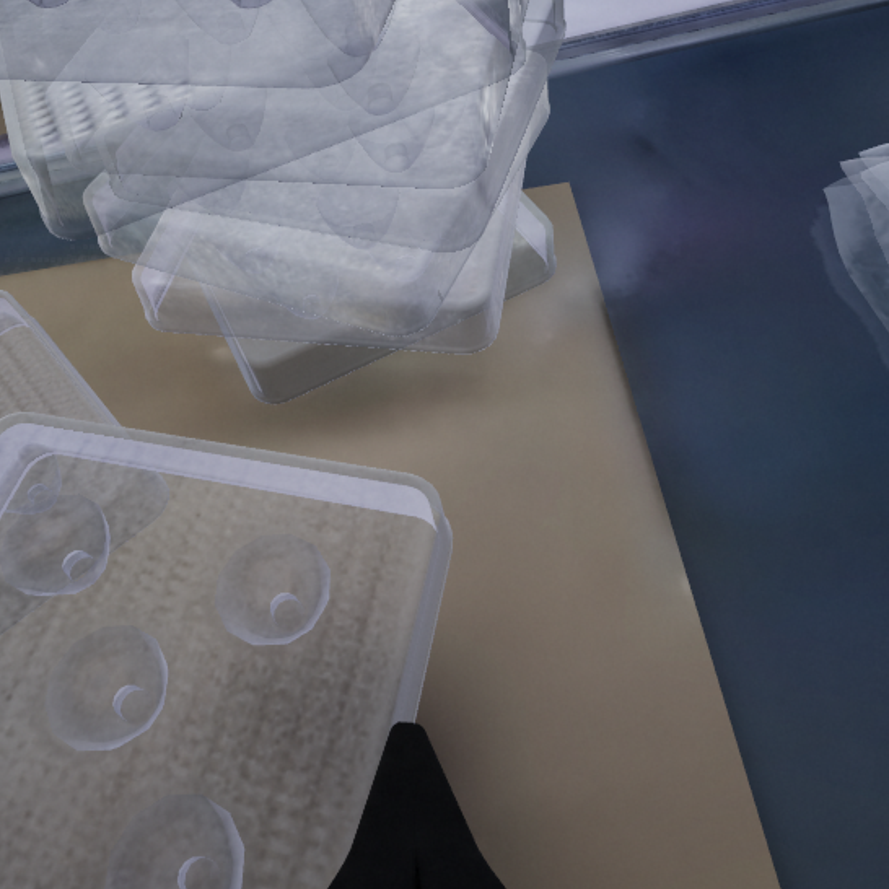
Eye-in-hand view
Ignoring sideways offset, the plastic tray at (450, 26) is ahead of the fingertips along the approach axis by 0.071 m.
Seen from the gripper's frame, the fingertips reach the surface at (367, 370) by moving 0.009 m left, 0.017 m up and 0.123 m forward.
With respect to the gripper tips, the lateral displacement of the plastic tray at (450, 26) is 0.009 m right.
In this image, the surface at (572, 560) sits on the gripper's right.
The forward offset of the surface at (572, 560) from the gripper's fingertips along the gripper's pointing direction is 0.063 m.
